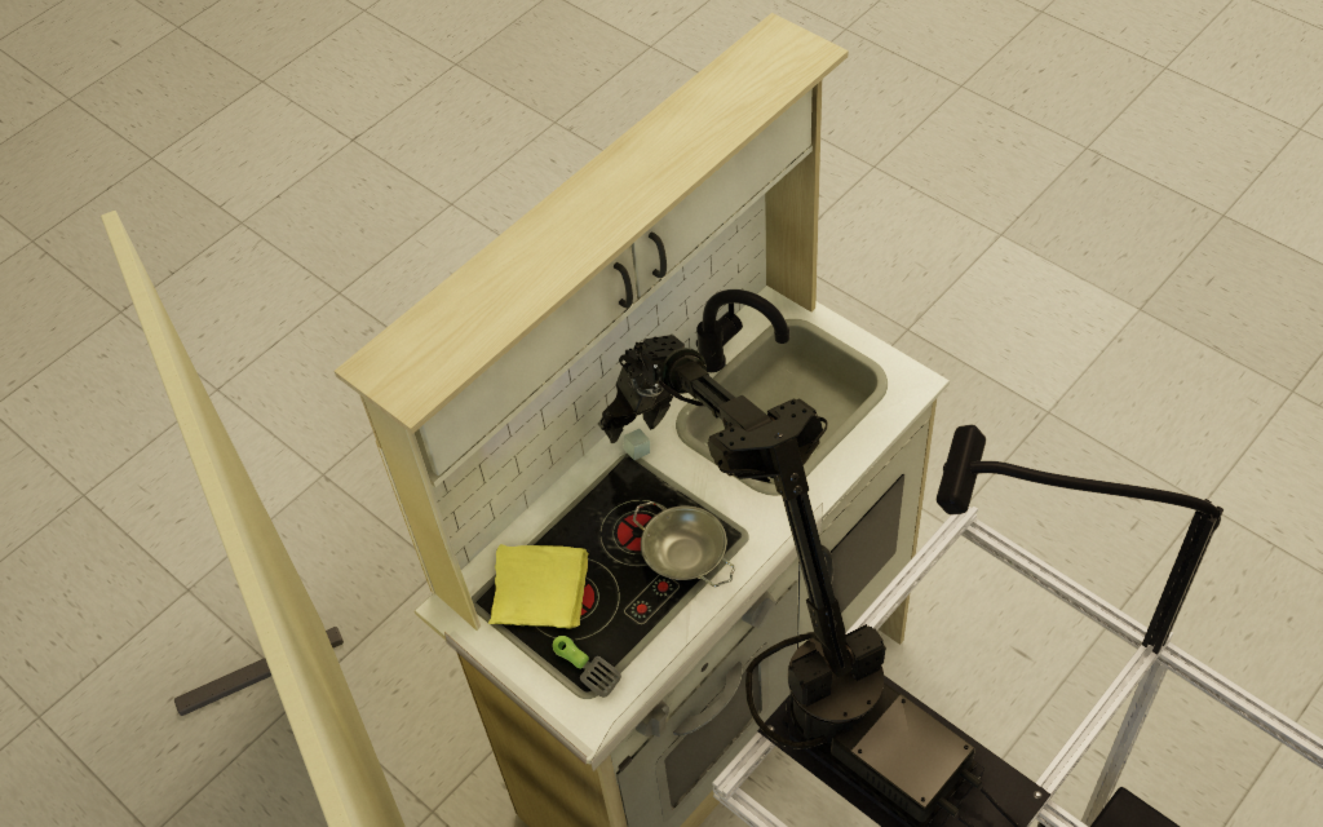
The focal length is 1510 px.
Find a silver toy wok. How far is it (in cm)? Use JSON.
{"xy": [680, 542], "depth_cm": 176.2}
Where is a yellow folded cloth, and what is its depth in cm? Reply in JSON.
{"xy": [535, 586], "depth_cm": 173.2}
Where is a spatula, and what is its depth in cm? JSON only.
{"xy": [570, 651], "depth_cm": 166.8}
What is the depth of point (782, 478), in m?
1.418
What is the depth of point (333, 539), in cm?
261.3
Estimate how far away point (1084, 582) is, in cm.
247.1
